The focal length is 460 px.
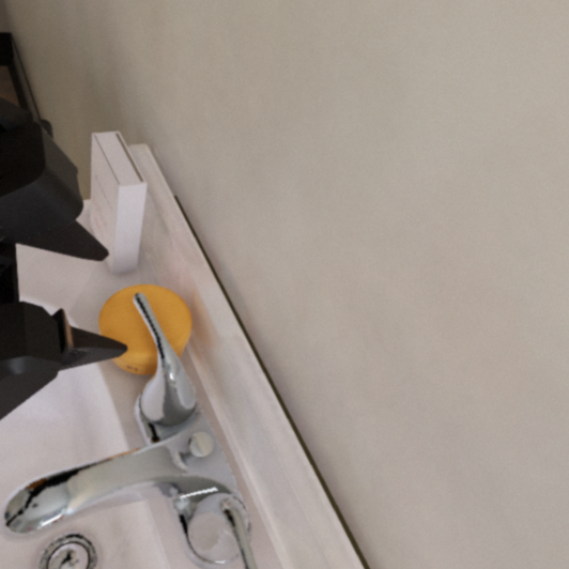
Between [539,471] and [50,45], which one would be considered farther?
[50,45]

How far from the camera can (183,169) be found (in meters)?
0.421

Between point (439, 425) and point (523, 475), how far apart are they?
41 millimetres

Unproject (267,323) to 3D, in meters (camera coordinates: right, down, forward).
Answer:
(-0.012, 0.029, 0.337)

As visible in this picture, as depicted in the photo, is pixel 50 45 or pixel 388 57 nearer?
pixel 388 57

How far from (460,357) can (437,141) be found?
0.084 m

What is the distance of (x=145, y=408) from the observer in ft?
1.125

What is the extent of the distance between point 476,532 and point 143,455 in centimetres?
20.1

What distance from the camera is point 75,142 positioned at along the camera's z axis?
1007mm

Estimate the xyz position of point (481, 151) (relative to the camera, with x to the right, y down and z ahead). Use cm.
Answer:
(6.6, -4.4, 15.8)

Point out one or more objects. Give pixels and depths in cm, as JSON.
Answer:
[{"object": "white box", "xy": [112, 168], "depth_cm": 38.5}, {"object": "basin stopper", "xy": [64, 558], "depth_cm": 40.5}, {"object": "chrome faucet", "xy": [132, 478], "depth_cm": 27.9}, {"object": "tap lever", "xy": [162, 394], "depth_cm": 32.8}]

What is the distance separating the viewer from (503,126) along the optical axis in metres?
0.150

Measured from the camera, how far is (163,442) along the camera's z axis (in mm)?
313

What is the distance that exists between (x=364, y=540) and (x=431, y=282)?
0.188 metres

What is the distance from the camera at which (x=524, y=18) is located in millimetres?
138

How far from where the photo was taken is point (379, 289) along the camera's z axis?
220mm

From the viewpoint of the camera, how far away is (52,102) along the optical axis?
3.955ft

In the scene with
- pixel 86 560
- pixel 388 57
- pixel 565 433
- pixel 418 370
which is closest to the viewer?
pixel 565 433
